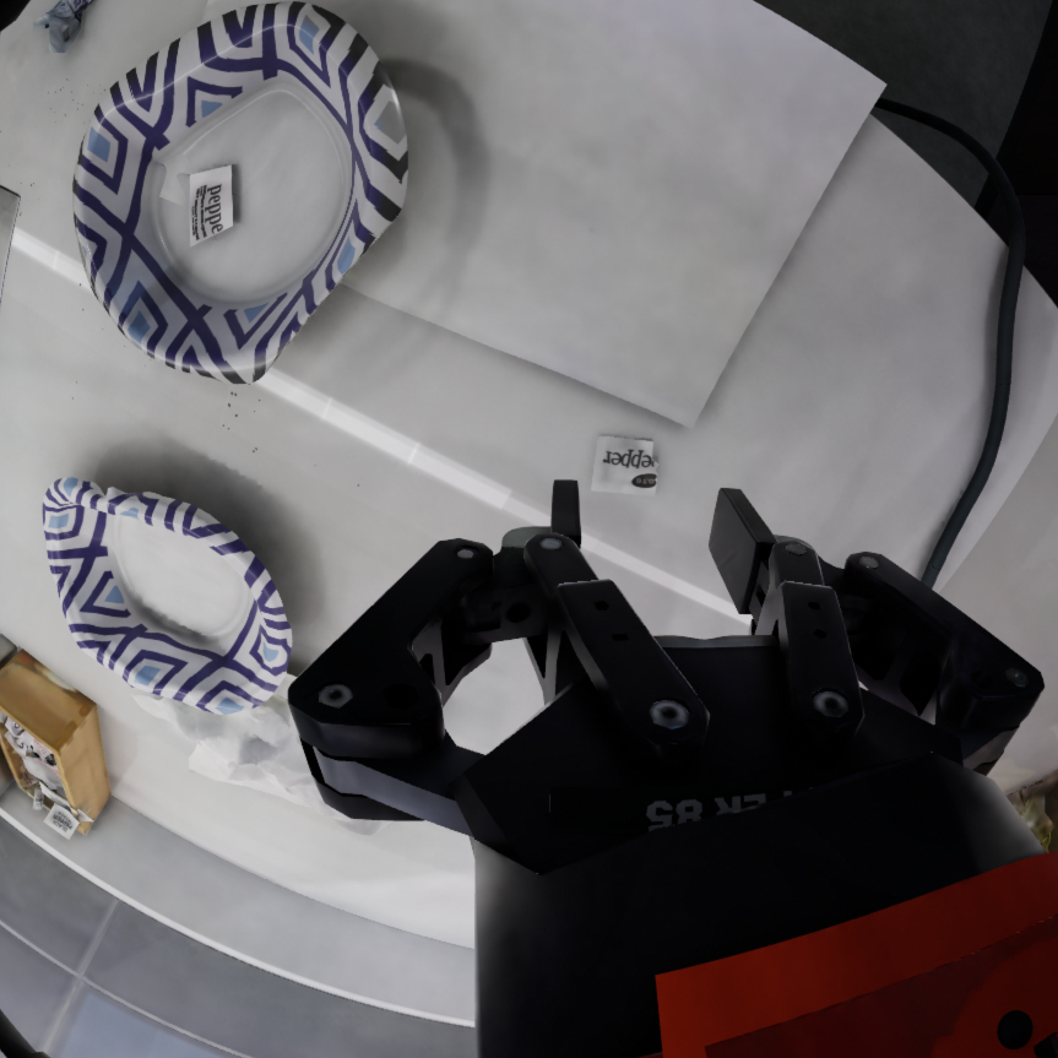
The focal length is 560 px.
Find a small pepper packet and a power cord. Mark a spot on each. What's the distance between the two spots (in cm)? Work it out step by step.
Small pepper packet: at (612, 455), depth ≈ 23.4 cm
Power cord: at (1000, 411), depth ≈ 20.9 cm
Offset across the image ≈ 19.8 cm
Depth offset = 23.4 − 20.9 = 2.5 cm
Total distance = √(offset across the image² + depth offset²) = √(19.8² + 2.5²) = 20.0 cm
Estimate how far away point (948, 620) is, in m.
0.092
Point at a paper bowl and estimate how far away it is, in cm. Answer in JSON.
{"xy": [274, 77], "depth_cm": 17.0}
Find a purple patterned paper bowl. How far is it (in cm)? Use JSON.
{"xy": [179, 623], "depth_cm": 27.4}
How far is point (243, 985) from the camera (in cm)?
30.9
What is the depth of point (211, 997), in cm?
28.0
